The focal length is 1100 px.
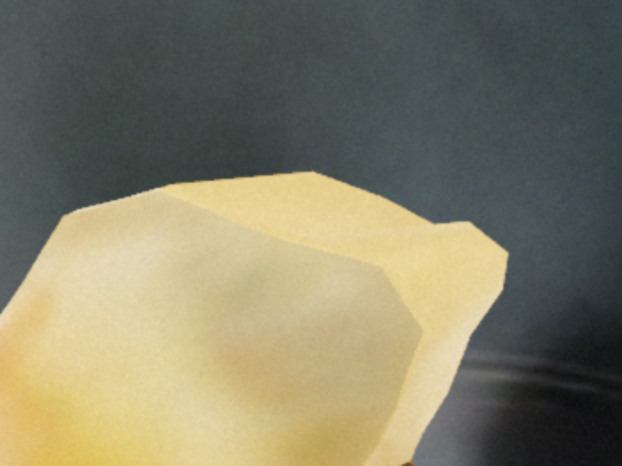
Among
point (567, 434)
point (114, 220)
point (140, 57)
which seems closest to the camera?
point (114, 220)

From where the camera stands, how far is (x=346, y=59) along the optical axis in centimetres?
16.9

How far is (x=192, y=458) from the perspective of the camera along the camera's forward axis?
0.13m

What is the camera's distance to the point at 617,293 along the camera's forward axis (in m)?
0.20

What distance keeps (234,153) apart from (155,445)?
2.46 inches

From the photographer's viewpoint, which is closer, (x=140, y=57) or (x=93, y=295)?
(x=93, y=295)

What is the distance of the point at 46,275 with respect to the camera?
0.12m

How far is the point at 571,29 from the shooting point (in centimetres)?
17.6

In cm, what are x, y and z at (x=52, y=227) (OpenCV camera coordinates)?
(-4.3, -0.1, 18.2)

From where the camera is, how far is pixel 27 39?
0.520ft

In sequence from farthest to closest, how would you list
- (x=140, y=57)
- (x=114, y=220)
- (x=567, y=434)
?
(x=567, y=434) > (x=140, y=57) > (x=114, y=220)

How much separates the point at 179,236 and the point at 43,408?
0.03 metres

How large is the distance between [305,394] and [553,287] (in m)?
0.09

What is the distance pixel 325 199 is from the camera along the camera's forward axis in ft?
0.40

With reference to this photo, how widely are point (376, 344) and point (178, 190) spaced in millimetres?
26

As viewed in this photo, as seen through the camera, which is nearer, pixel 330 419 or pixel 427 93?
pixel 330 419

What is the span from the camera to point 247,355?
4.64 inches

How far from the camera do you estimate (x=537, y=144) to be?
183 millimetres

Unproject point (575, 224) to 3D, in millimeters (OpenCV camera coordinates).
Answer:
(45, -2, 192)

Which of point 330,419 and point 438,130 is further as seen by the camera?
point 438,130

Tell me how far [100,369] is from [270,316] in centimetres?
2.2

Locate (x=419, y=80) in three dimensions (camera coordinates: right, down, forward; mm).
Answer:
(17, -24, 174)

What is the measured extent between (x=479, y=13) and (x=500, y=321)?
0.198ft
